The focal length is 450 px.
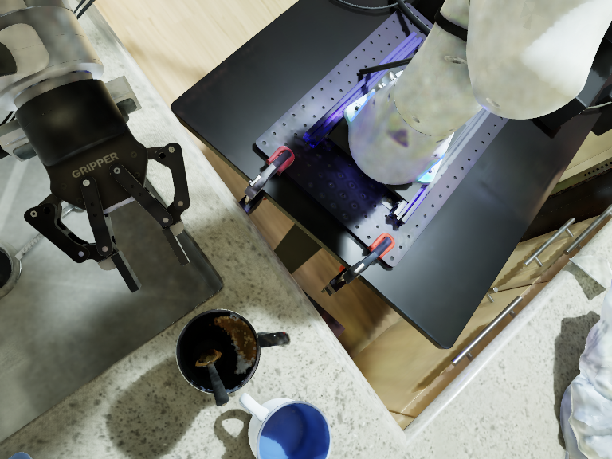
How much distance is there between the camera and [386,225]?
2.446 feet

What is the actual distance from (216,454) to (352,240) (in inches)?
14.50

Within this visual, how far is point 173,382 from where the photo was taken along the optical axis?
60.3cm

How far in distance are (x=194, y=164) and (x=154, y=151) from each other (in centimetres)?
30.5

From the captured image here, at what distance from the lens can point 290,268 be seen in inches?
47.75

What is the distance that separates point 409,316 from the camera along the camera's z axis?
724 mm

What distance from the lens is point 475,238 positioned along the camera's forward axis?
31.31 inches

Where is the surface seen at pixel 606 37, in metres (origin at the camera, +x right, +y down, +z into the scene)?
(0.594, -0.381, 0.893)

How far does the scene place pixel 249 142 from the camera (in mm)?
740

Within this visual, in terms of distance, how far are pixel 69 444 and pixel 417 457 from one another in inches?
18.50

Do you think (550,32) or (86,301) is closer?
(550,32)

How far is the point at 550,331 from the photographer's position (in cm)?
77.3

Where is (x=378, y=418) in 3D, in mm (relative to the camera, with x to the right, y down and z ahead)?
(106, 276, 658)

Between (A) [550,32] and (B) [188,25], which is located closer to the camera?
(A) [550,32]

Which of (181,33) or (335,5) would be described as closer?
(335,5)

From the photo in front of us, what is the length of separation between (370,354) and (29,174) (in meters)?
0.991

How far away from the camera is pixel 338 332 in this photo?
146.9 cm

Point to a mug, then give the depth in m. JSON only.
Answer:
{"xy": [272, 420], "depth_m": 0.613}

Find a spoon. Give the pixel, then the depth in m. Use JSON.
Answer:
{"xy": [220, 394], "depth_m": 0.448}
